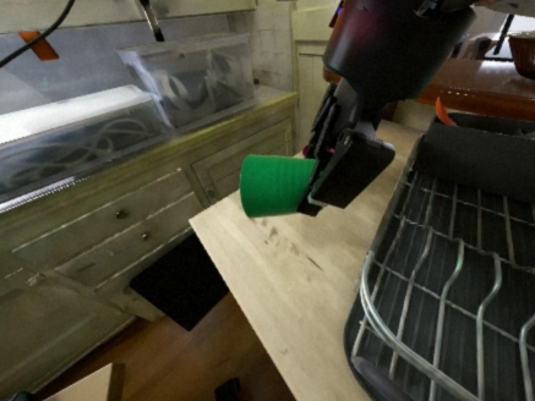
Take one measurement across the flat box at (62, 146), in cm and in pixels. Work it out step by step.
True span ≈ 11.2 cm
Opposite edges: (58, 132), (69, 168)
Span in pixels = √((69 − 58)² + (168 − 132)²) = 38 px
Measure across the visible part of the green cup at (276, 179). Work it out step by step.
True span ≈ 6.3 cm
Opposite edges: (275, 216), (278, 156)
Span in pixels = √((278 − 275)² + (216 − 156)²) = 60 px
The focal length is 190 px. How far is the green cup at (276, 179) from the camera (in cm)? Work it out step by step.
Distance from the camera = focal length × true span / span in pixels = 190 × 6.3 / 60 = 19.9 cm
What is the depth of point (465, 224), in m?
0.288
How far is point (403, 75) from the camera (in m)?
0.105
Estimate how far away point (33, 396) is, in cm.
24.2
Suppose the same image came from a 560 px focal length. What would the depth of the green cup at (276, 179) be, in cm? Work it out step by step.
Distance from the camera = focal length × true span / span in pixels = 560 × 6.3 / 60 = 58.8 cm
